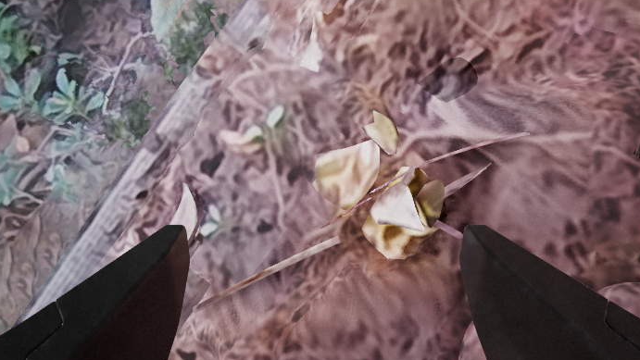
Operator: Would you say the dried arched leaf near <320, 31> sits under 20 inches away from the camera?
Robot: Yes
Operator: Depth-wise, which is further back, the dry twig near <269, 271> or point <530, 187>?
Robot: The dry twig near <269, 271>
Operator: What's nearer the camera in this picture, point <412, 263> or the dried cream leaf near <345, 186>?
Robot: Point <412, 263>
Operator: whats closer to the camera point <374, 152> or point <540, 330>
Robot: Point <540, 330>
Operator: Need depth of point <166, 316> from the camera. [inches] A rough figure will do.
Robot: 4 inches
Operator: So how far away from us is point <85, 353> in this picture in inches? A rough figure will do.
Robot: 3 inches
